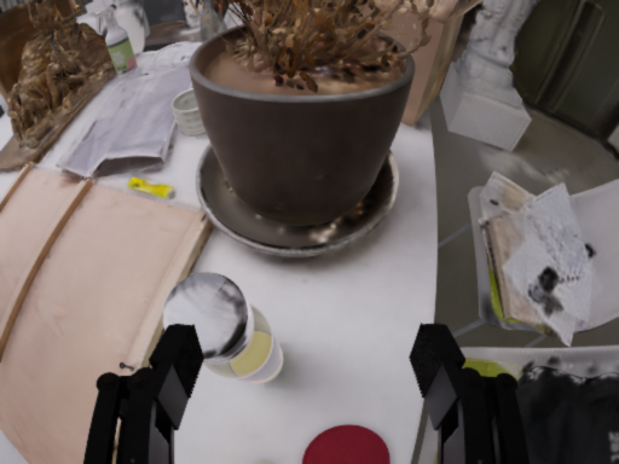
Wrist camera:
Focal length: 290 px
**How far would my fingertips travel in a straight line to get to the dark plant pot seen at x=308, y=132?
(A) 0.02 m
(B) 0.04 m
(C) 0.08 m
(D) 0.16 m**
D

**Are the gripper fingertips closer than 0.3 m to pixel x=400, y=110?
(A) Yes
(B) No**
A

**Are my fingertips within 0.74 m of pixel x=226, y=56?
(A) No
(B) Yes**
B

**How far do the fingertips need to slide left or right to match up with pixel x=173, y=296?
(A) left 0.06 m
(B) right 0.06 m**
A

